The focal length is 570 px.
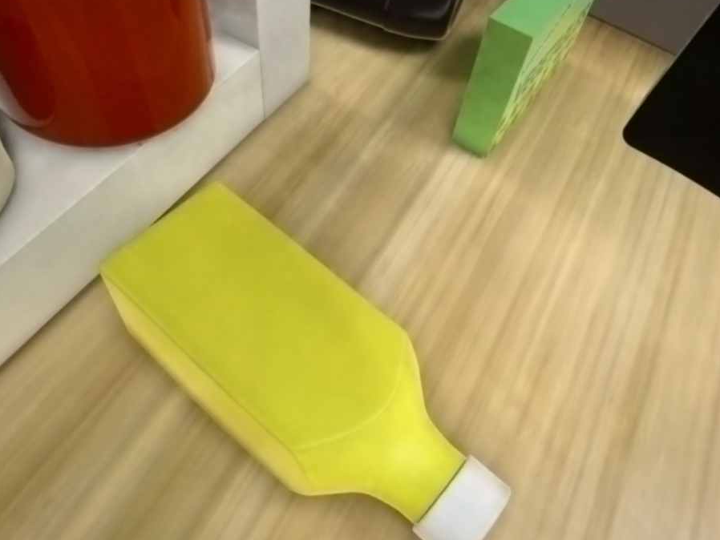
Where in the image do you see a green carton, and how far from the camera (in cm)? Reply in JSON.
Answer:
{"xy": [527, 30], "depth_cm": 21.6}

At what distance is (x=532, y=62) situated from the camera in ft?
0.777

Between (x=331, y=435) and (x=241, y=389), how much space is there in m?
0.027

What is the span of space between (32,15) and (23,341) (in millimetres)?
108

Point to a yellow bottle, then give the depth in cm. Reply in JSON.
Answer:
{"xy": [202, 277], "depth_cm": 17.3}

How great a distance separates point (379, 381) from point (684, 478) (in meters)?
0.119

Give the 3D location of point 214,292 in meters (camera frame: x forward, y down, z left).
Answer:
(0.171, 0.006, 0.043)

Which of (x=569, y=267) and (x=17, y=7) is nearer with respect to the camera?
(x=17, y=7)

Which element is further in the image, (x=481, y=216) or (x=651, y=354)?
(x=481, y=216)

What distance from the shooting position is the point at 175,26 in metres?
0.178

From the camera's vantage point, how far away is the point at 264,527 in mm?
178

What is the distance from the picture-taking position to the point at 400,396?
0.160m

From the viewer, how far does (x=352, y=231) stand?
0.790 ft

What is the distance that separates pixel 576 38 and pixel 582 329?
0.628 feet

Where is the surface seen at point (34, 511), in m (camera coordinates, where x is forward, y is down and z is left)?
(0.176, 0.073, 0.098)

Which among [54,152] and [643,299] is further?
[643,299]

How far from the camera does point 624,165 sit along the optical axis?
0.275 metres

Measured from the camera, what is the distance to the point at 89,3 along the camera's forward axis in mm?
155

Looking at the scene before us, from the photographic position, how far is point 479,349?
0.216 meters
